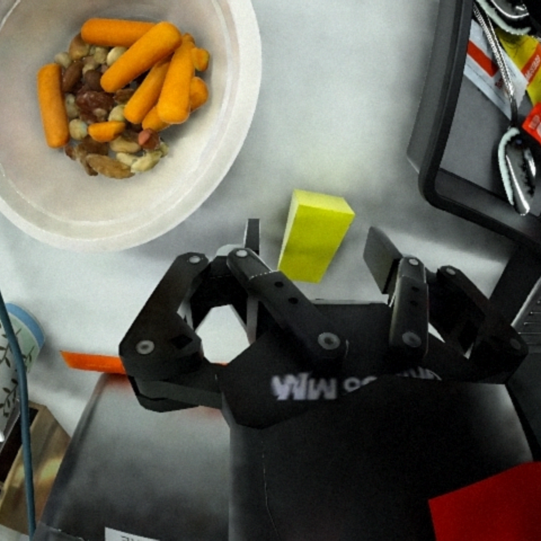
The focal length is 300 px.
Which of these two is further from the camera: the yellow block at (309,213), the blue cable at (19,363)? the blue cable
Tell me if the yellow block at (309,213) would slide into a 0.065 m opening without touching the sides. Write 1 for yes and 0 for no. 1
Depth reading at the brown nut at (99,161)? ~0.139 m
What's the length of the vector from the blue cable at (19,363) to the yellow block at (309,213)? ~0.246 m
